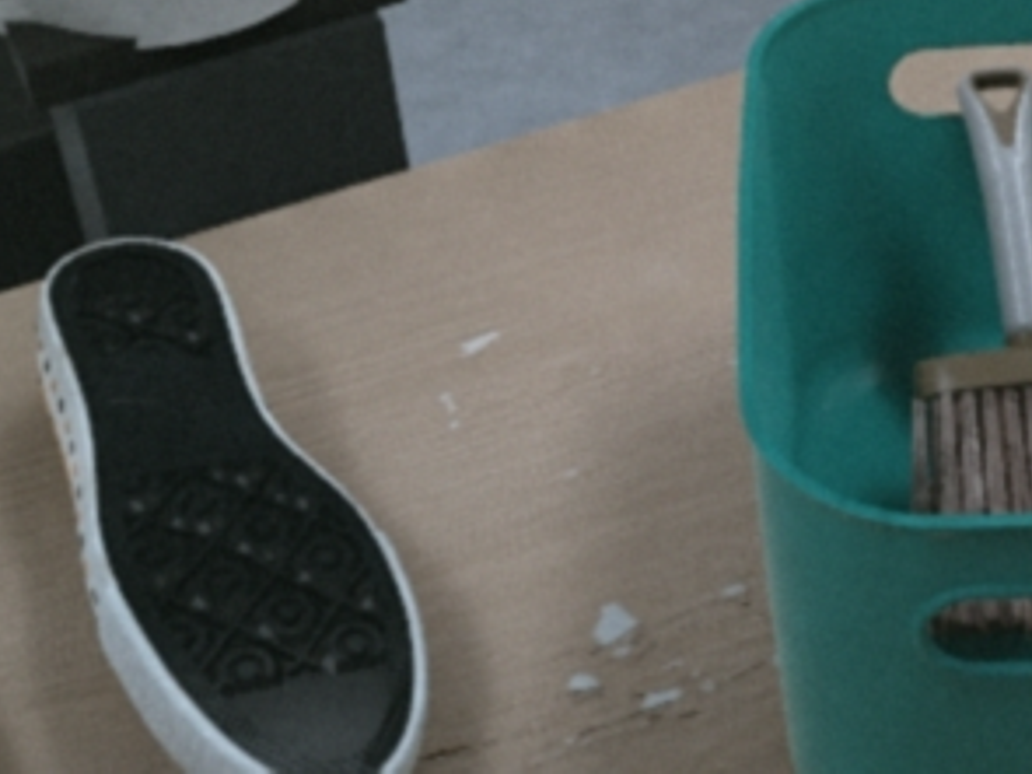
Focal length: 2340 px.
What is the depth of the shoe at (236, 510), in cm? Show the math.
True span ≈ 7.9 cm
Edges: (80, 548), (342, 486)
Apparent span = √((342 − 80)² + (548 − 486)²) = 269 px
Distance = focal length × true span / apparent span = 2340 × 7.9 / 269 = 68.7 cm
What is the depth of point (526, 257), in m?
0.88
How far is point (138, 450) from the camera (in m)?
0.71
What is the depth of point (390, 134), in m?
1.07
